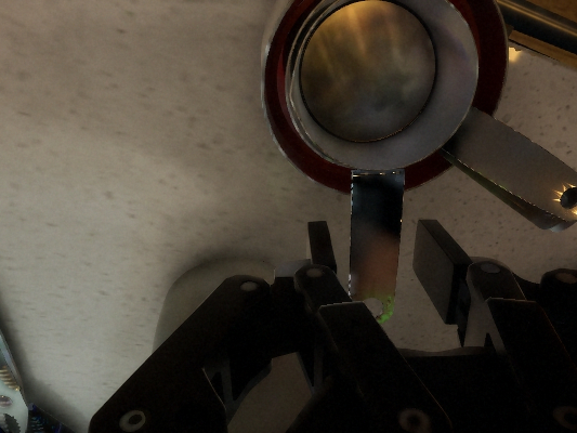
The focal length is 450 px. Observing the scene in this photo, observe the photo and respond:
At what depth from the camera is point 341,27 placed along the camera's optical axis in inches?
6.10

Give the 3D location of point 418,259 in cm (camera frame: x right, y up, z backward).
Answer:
(4.8, -1.6, -16.8)

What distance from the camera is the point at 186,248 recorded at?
0.233m

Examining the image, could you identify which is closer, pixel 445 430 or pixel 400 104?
pixel 445 430

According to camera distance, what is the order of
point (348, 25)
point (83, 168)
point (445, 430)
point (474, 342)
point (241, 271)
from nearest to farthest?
1. point (445, 430)
2. point (474, 342)
3. point (348, 25)
4. point (83, 168)
5. point (241, 271)

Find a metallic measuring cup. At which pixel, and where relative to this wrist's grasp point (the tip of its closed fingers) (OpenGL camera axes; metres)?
(343, 89), offset (-0.011, 0.056, 0.010)

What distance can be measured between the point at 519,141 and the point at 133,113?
0.149 meters

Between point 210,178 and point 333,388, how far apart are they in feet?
0.464

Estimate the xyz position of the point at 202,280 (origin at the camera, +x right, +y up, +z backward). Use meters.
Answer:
(-0.043, -0.032, -0.225)

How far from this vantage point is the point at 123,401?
8.3cm

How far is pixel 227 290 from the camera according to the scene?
0.118 m

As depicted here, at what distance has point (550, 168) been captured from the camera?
0.533ft

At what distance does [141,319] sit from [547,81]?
0.794 feet

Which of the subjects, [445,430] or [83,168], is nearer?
[445,430]

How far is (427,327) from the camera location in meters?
0.301

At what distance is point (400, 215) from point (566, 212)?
68mm

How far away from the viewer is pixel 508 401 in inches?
3.33

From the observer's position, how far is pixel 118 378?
0.926 feet
